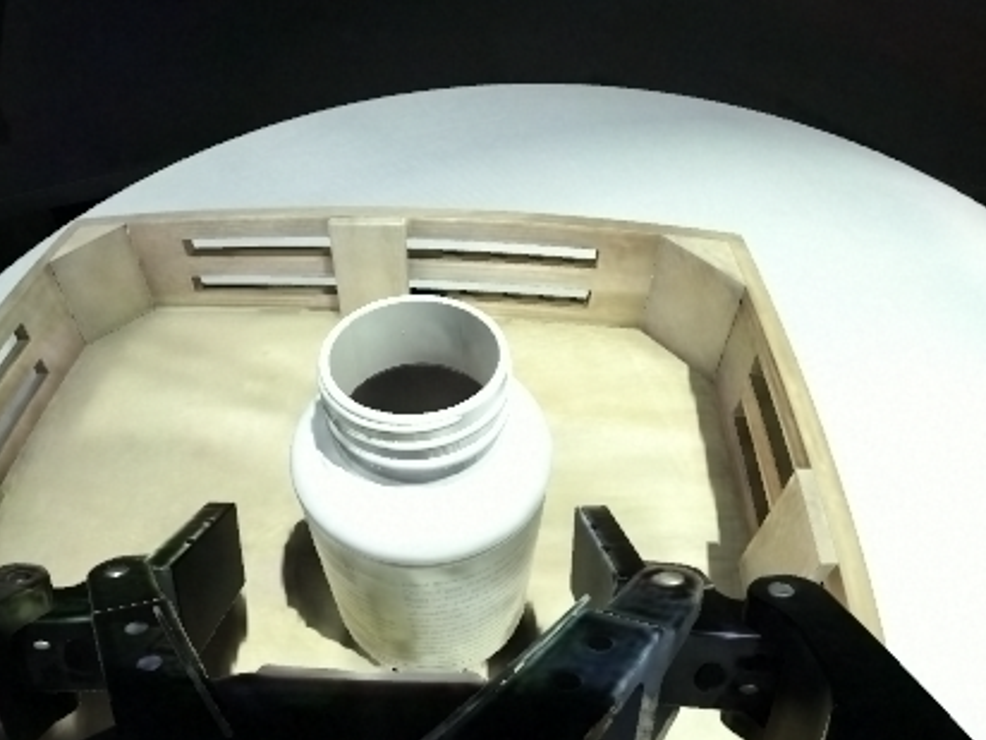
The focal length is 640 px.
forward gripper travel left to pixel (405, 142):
0.300 m
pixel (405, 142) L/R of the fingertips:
Left
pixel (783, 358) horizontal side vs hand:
Right
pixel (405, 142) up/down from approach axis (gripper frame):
Up 0.157 m
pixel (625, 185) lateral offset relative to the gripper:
Right 0.117 m
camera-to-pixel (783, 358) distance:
0.183 m
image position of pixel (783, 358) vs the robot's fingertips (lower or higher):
Higher
